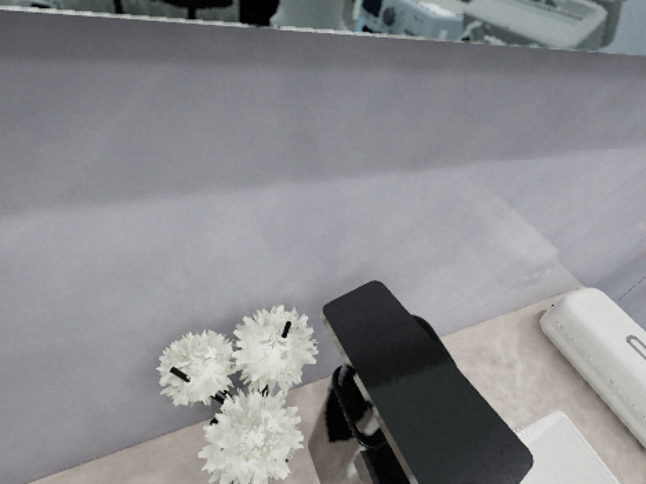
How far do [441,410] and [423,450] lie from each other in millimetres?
19

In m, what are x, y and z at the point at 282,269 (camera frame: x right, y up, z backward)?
(-0.021, -0.015, -0.196)

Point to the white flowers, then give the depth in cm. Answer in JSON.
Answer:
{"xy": [267, 360], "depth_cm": 18.6}

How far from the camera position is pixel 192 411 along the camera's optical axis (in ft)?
0.893

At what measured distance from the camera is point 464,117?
6.59 inches

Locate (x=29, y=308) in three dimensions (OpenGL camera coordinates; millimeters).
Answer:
(-115, -26, -152)

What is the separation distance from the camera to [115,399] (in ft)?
0.728

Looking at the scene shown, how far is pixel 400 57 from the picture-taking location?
0.439 feet

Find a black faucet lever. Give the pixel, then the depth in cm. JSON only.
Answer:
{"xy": [381, 338], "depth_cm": 17.2}

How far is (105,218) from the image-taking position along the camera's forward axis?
137mm

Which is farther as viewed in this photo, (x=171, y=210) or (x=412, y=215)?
(x=412, y=215)

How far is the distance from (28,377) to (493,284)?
1.085 ft

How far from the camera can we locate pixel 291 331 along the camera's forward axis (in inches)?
7.57

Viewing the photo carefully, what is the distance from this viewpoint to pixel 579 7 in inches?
4.85

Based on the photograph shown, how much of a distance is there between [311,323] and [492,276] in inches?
6.76

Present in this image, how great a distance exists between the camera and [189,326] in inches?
7.87

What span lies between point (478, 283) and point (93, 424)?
11.63 inches

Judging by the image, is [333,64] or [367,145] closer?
[333,64]

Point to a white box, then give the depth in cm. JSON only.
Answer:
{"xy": [621, 407], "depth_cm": 32.5}

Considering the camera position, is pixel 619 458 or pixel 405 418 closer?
pixel 405 418
